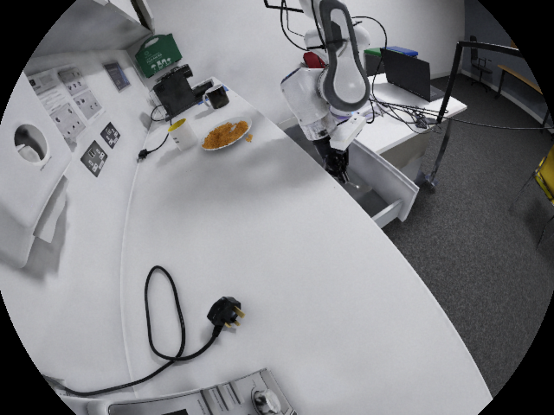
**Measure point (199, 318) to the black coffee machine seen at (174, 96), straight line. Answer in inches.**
44.1 inches.

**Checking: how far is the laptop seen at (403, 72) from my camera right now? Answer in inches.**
29.0 inches.

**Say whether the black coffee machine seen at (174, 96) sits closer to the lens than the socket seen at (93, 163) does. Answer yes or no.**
No.

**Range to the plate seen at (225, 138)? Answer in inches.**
22.8 inches.

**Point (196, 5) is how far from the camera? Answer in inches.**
36.8 inches.

